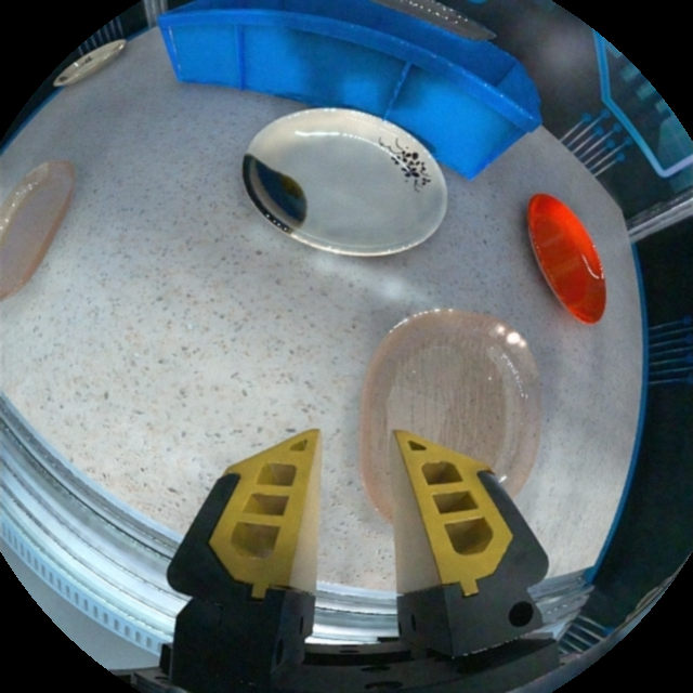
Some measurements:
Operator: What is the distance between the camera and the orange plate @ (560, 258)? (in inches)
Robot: 8.9 in.
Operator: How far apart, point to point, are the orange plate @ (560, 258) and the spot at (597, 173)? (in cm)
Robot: 40.2 cm.
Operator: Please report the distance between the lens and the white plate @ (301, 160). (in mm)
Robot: 175 mm.
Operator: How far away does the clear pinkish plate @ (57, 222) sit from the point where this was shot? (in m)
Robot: 0.114 m.
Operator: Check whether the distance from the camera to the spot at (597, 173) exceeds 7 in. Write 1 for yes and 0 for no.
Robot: 1
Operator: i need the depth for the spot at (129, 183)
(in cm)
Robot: 14.8 cm.
